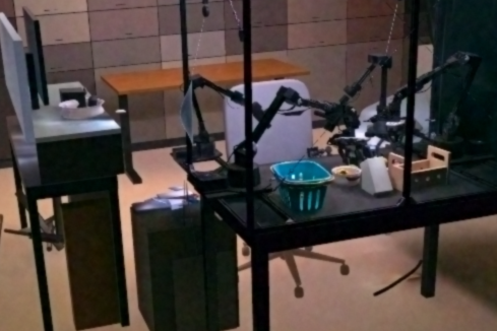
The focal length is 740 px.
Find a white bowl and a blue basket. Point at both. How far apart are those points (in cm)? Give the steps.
White bowl: at (90, 111), depth ≈ 337.7 cm
Blue basket: at (311, 167), depth ≈ 285.8 cm
Gap across the image ≈ 96.5 cm
Depth gap = 337.7 − 285.8 = 51.9 cm
Total distance = √(gap across the image² + depth gap²) = √(96.5² + 51.9²) = 109.6 cm
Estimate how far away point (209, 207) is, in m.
3.145
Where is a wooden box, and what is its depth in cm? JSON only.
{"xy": [432, 171], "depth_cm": 286.2}
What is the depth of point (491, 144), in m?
3.178
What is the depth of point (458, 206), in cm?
273.5
